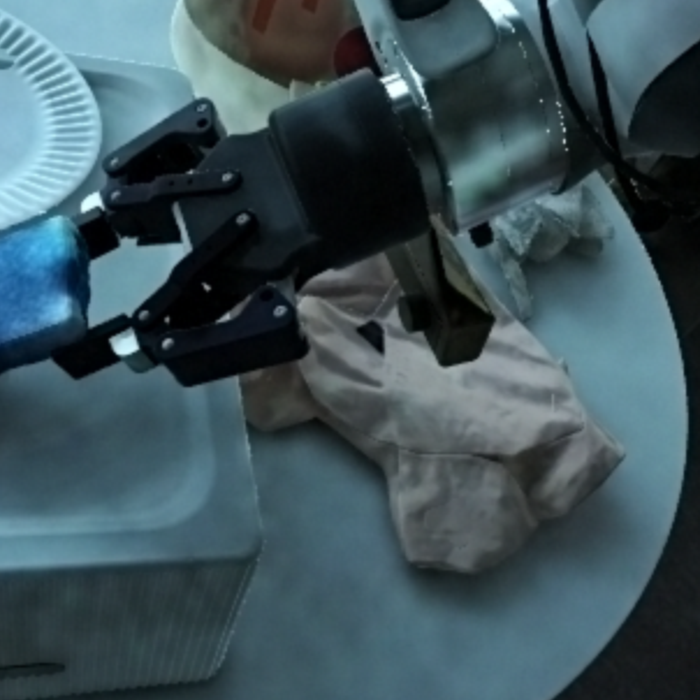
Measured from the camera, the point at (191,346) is 0.317 metres away.
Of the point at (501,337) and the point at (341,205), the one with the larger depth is the point at (501,337).
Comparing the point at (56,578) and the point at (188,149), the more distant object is the point at (188,149).
